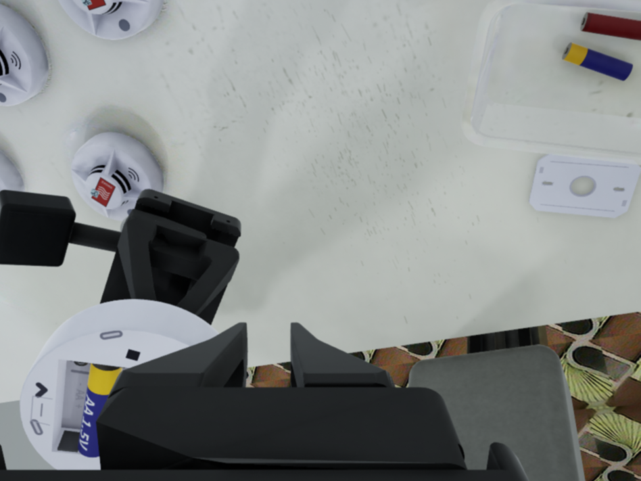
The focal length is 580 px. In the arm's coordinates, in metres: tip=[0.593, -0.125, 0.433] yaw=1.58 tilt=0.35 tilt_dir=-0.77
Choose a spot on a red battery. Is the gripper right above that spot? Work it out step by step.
Red battery: at (605, 24)
Where the gripper would land: (389, 40)
Error right in the image ≈ 0.157 m
Error up in the image ≈ 0.027 m
Image right, in the arm's axes = (cos(yaw), sin(yaw)) = (cos(1.58), sin(1.58)) = (-0.009, 1.000)
Image up, in the arm's axes = (-sin(yaw), cos(yaw)) = (-1.000, -0.009)
Move = error right * image right + error up * image up = 0.157 * (-0.009, 1.000) + 0.027 * (-1.000, -0.009) = (-0.028, 0.157) m
Target = tip + move = (0.593, -0.125) + (-0.028, 0.157) = (0.565, 0.032) m
Length of the move = sqrt((-0.028)^2 + 0.157^2) = 0.159 m
Lined up (within 0.02 m)? 0.159 >= 0.02, so no
